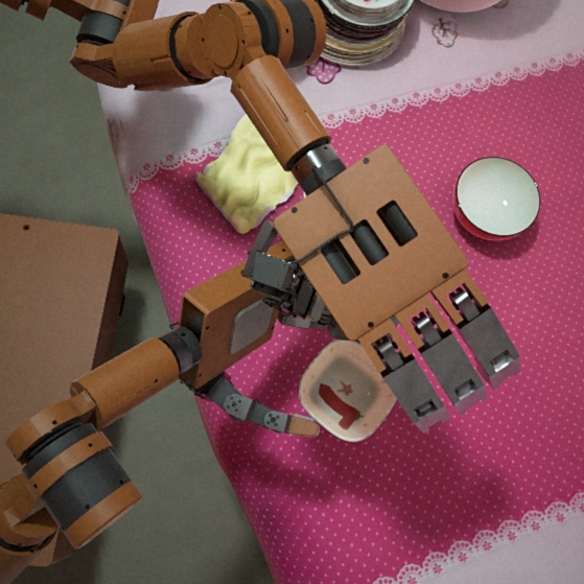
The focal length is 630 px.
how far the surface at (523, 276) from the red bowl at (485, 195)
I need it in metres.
approx 0.142 meters
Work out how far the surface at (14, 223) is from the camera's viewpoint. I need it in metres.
1.150 meters, roughly.
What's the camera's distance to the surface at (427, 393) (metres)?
0.536 meters or so.
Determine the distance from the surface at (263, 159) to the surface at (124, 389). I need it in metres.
Looks like 0.516 meters.
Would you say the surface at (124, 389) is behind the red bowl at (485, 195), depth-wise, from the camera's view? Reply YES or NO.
NO
